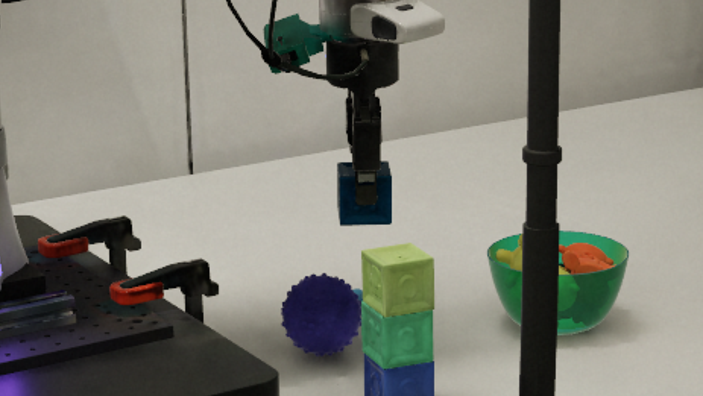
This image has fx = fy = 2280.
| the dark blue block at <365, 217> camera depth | 238 cm. |
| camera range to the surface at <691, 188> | 296 cm. |
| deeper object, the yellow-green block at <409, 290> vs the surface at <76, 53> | The surface at <76, 53>. |
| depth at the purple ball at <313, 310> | 236 cm. |
